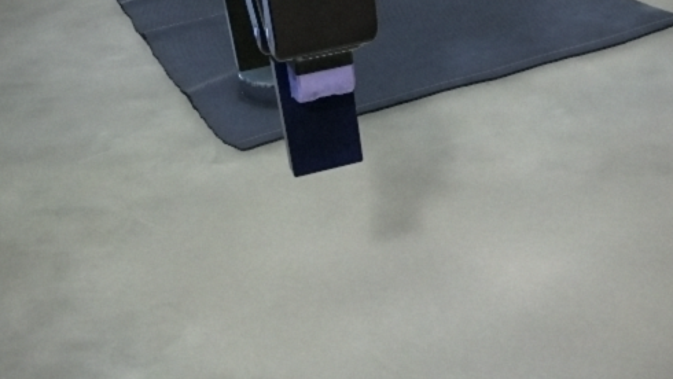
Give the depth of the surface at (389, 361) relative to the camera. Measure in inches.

14.6 in.

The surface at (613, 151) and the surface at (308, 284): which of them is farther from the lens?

The surface at (613, 151).

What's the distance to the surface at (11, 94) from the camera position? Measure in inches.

25.2 in.

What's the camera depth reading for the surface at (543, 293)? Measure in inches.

15.7 in.

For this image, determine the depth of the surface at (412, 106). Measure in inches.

22.1 in.

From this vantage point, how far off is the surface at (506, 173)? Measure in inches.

19.1 in.

